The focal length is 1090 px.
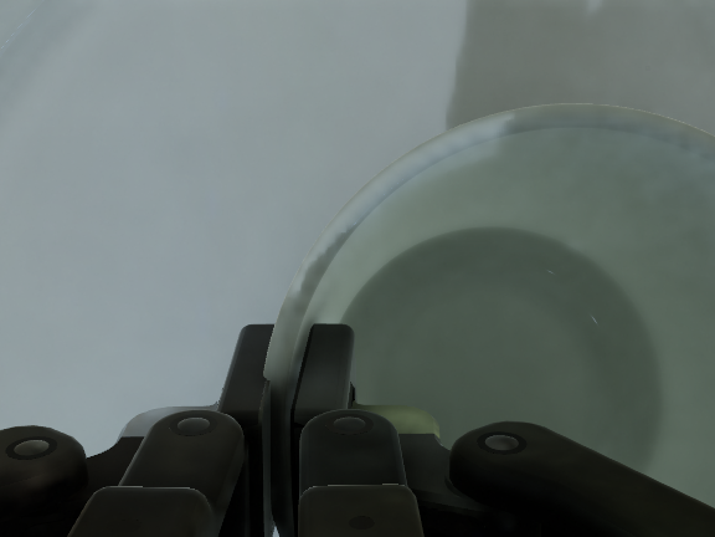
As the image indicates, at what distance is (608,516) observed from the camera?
0.11 meters

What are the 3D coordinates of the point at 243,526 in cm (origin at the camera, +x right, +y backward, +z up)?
(-1.4, -13.6, -3.2)

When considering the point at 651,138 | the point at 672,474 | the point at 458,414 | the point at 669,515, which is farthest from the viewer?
the point at 458,414

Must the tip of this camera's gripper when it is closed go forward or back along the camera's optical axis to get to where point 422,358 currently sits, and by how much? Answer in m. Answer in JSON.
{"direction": "forward", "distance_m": 0.065}

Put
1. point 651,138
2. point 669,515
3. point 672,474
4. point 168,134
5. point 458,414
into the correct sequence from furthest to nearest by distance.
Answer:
point 168,134
point 458,414
point 672,474
point 651,138
point 669,515

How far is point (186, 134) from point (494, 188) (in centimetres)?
9.7

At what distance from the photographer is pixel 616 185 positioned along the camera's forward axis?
18.6 centimetres

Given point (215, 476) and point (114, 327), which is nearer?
point (215, 476)

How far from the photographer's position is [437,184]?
6.88 inches

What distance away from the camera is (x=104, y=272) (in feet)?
0.86

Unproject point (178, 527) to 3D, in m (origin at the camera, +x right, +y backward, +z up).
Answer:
(-0.017, -0.103, -0.024)

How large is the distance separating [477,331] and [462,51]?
0.07 metres

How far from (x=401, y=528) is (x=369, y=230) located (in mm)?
74

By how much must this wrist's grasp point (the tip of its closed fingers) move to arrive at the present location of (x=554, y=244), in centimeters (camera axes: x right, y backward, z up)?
(5.3, -5.9, 2.4)

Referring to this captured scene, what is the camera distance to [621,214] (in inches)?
7.87

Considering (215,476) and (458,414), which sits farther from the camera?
(458,414)

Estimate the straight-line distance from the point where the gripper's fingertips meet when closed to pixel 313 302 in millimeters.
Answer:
25

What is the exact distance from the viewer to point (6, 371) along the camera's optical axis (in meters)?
0.26

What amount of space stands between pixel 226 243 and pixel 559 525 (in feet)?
0.53

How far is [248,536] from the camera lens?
14.4 cm

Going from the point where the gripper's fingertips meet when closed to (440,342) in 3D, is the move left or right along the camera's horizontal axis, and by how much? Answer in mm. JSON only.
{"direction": "right", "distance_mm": 29}

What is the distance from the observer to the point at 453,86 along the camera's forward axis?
0.880 ft

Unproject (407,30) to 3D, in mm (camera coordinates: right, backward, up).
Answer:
(12, -269, 59)

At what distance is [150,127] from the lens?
26.5 cm

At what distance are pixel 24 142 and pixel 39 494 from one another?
0.16 m

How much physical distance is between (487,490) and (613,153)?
0.07m

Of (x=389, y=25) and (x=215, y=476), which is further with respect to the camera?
(x=389, y=25)
